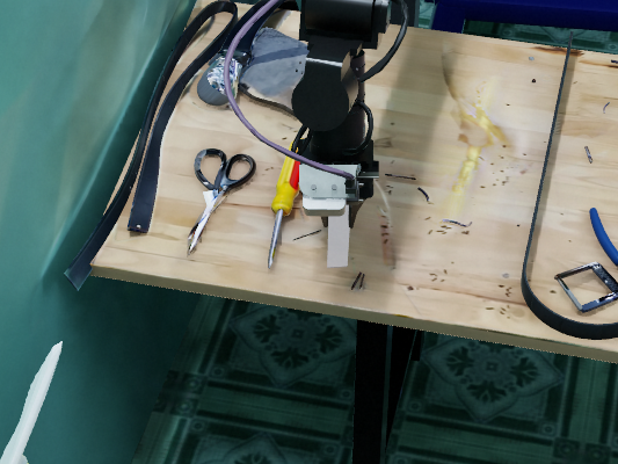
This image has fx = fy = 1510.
(1) I want to know how far the spot at (350, 209) is from the camera.
Solution: The camera is 1.59 m from the spot at (350, 209).
(2) Camera distance of the metal belt buckle at (603, 301)?
Solution: Roughly 1.58 m.
(3) Could you figure out which of the spot at (259, 374) and the long black belt strap at (78, 273) is farther away?
Solution: It's the spot at (259, 374).
(4) Could you work out the distance between the black handled scissors at (197, 229) and the long black belt strap at (78, 273)?
Solution: Roughly 0.14 m.
(5) So how far away from us is the spot at (33, 204) in this picture?
Solution: About 1.56 m from the camera.
(6) Which is further off, the spot at (202, 355) or the black handled scissors at (197, 229)?
Solution: The spot at (202, 355).
(7) Say how much deeper the spot at (319, 377) sits than the spot at (89, 150).
Solution: Roughly 0.51 m.
